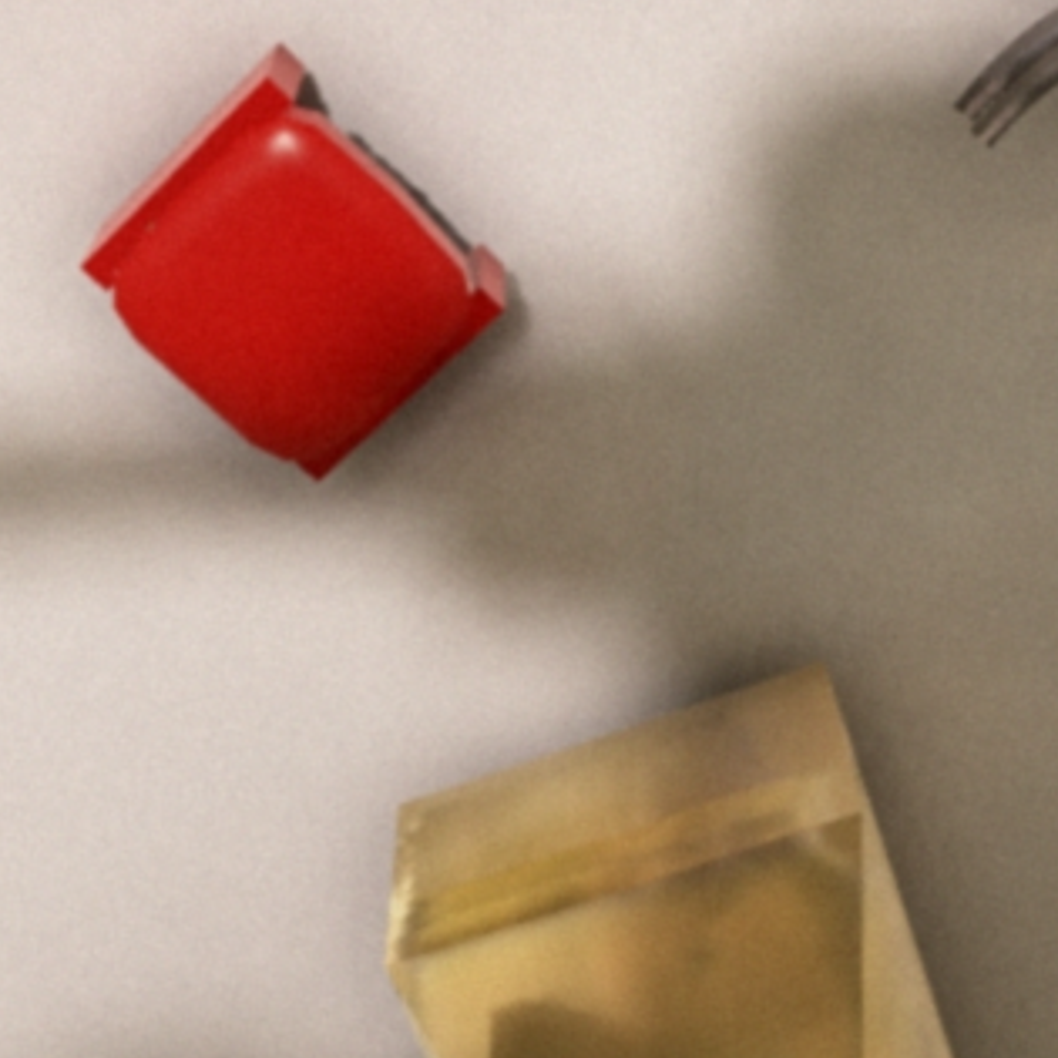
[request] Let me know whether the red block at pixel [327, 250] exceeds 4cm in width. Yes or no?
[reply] No
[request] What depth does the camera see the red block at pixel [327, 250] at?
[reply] 11cm
